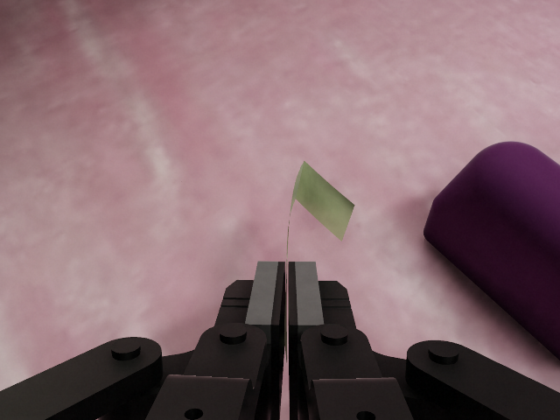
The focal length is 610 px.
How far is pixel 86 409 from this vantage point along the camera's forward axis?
0.093 m

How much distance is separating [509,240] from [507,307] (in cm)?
2.7

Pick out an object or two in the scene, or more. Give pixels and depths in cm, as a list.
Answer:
- purple block (543, 257): 16.3 cm
- green strip (305, 192): 18.3 cm

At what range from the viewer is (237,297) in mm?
139

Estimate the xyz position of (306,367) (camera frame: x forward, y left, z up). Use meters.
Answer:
(0.101, -0.004, -0.026)

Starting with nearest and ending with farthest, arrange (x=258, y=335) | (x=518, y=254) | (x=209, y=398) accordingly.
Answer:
(x=209, y=398)
(x=258, y=335)
(x=518, y=254)

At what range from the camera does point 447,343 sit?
4.15 inches

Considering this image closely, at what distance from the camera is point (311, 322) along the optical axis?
11.8 centimetres

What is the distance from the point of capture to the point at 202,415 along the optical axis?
8.1 cm

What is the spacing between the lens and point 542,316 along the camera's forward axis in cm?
17.5

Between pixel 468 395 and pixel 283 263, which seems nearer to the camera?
pixel 468 395

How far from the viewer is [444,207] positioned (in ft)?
0.613

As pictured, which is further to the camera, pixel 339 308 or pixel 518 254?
pixel 518 254

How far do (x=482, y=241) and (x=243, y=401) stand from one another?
0.384ft

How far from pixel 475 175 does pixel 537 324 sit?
0.047 m

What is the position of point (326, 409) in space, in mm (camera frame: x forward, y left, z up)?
(81, -6, -26)

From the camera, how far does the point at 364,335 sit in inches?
4.38
